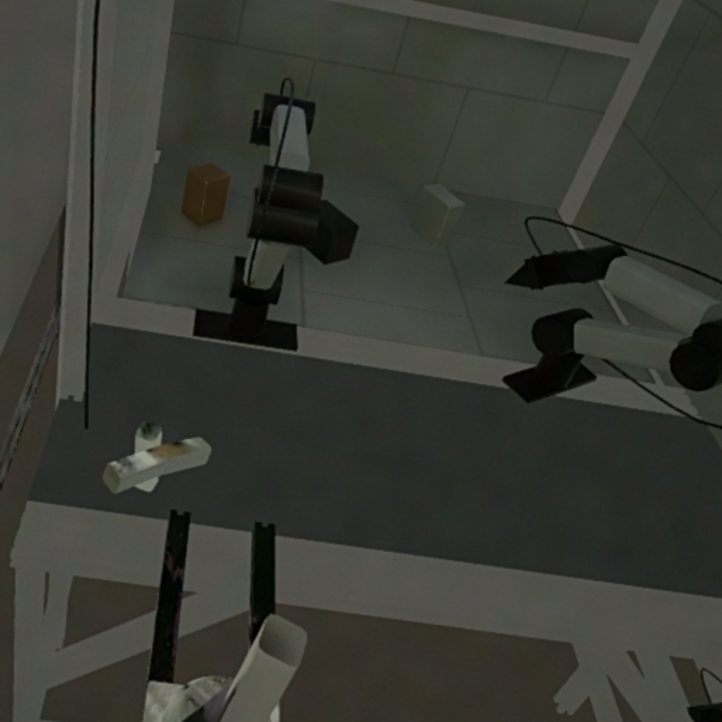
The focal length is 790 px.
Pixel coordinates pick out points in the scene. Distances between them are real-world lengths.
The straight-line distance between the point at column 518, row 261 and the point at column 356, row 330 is 0.58 m.
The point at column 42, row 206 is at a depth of 1.55 m.
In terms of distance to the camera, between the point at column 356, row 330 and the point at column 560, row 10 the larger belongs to the point at column 560, row 10.
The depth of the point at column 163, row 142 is 2.00 m.
